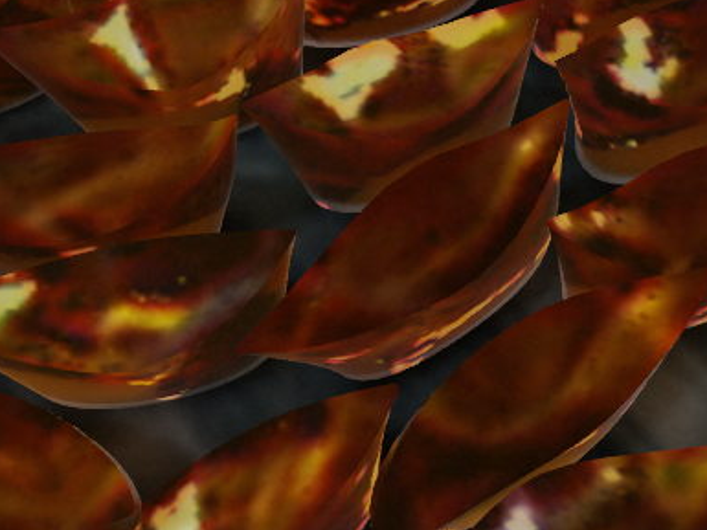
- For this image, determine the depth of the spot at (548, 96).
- Approximately 7.3 in.
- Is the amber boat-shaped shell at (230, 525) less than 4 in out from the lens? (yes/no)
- No.
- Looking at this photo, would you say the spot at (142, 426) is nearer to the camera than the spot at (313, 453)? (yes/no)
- No.
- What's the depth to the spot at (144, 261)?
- Approximately 6.1 in.
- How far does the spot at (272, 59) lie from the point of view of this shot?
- Approximately 6.8 in.
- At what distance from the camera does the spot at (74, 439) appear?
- Approximately 5.5 in.
